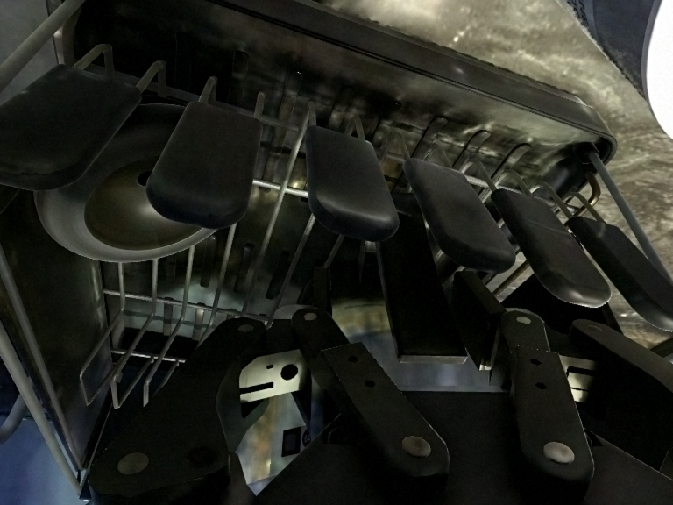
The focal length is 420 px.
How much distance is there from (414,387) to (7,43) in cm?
48.6

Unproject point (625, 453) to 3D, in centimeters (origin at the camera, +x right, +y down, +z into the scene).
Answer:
(5.9, 4.1, 8.6)

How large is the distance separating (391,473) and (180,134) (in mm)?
118

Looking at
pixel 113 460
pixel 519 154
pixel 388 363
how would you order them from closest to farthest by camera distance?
pixel 113 460 → pixel 388 363 → pixel 519 154

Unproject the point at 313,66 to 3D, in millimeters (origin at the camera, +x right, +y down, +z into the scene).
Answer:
(-13, -102, 231)

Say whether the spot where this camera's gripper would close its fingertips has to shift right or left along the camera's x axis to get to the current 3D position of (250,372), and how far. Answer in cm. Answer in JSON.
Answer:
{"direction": "left", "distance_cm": 4.6}

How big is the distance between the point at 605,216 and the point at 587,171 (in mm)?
112

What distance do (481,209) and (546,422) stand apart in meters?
0.094

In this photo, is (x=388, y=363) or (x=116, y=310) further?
(x=116, y=310)

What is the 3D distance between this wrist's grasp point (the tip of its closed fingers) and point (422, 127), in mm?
138

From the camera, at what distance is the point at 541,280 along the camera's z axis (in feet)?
0.503

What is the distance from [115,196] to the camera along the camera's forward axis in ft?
0.627

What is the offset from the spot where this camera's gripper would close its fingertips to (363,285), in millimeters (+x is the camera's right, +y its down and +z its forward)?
(-5, 5, 90)

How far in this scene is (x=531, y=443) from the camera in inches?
3.05

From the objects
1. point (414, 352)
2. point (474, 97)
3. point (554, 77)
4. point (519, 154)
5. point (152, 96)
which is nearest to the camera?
point (414, 352)

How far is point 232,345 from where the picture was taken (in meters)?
0.109

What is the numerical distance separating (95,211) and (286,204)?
15.3 cm

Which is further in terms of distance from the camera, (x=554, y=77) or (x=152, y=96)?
(x=554, y=77)

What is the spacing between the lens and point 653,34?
0.070 metres

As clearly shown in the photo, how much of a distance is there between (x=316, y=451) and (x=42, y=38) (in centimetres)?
17.0

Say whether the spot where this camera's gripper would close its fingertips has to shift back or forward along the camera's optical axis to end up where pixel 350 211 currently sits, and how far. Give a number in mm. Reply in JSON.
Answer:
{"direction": "back", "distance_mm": 54}

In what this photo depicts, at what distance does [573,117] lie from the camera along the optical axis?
0.772 ft

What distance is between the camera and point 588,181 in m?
0.254

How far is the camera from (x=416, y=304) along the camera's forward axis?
16.9 cm

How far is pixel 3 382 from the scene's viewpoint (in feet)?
1.441

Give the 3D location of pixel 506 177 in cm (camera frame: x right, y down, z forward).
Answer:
(12.0, -5.3, 29.9)

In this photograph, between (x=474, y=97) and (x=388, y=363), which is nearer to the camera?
(x=388, y=363)
